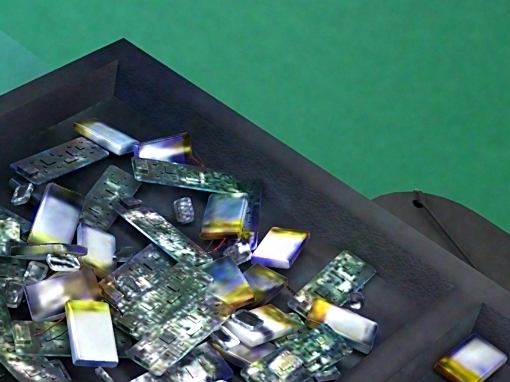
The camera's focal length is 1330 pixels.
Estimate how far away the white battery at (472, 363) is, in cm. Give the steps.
True size ≈ 2.0 cm
Edges: (457, 345), (485, 379)
Size in the image = √((485 − 457)² + (379 − 345)²) = 44 px
Depth = focal length × true size ÷ size in the image = 1330 × 2.0 ÷ 44 = 60.5 cm
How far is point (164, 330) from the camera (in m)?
0.551
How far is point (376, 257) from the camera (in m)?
0.617
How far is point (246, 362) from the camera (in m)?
0.549
